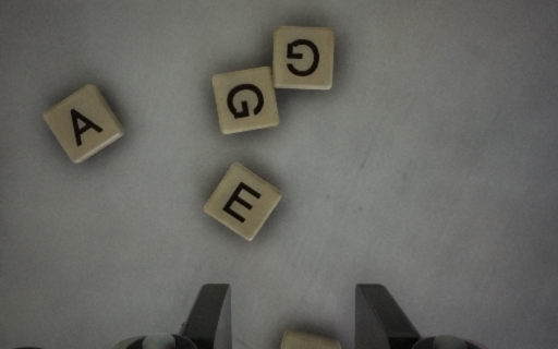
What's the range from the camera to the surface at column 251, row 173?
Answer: 16.0 cm
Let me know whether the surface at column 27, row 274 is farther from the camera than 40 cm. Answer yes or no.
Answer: no
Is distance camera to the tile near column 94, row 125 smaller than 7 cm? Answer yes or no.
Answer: no
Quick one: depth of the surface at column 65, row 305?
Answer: 16.9 cm
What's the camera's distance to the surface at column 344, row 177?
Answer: 16.4 cm
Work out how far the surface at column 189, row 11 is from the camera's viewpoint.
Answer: 16.1 cm
